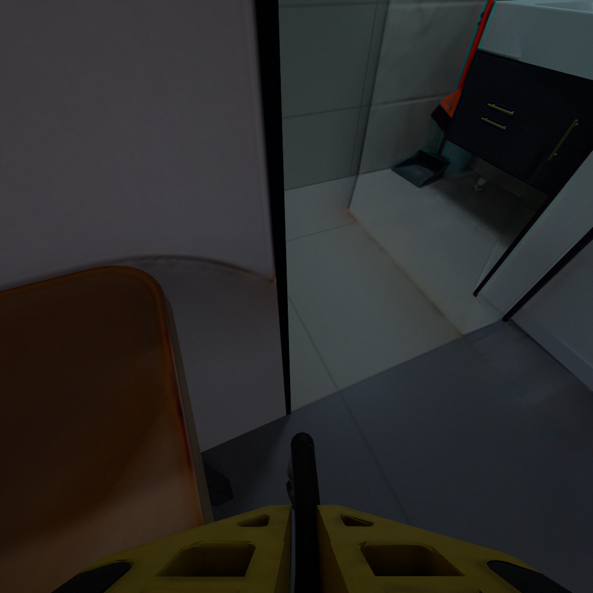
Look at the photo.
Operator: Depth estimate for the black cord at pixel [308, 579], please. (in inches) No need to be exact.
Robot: It's roughly 2 inches from the lens.
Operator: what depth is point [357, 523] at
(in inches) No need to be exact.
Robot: That's 2 inches.
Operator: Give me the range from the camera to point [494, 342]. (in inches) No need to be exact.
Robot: It's about 42 inches away.
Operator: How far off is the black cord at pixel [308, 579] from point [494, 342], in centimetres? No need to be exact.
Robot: I'd say 128 centimetres.
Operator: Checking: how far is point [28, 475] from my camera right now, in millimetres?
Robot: About 164 millimetres from the camera.
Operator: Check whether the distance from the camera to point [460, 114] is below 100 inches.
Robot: Yes.
